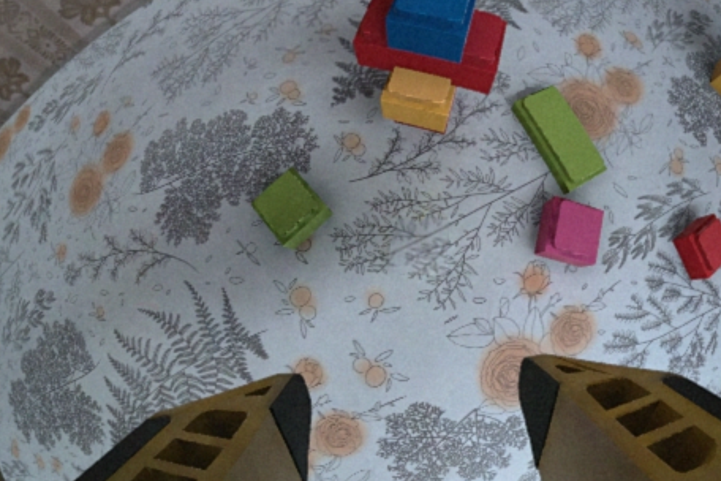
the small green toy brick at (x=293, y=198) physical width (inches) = 1.2
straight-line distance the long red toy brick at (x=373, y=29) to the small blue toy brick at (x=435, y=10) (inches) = 1.3
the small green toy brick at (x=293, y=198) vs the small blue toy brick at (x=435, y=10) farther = small green toy brick
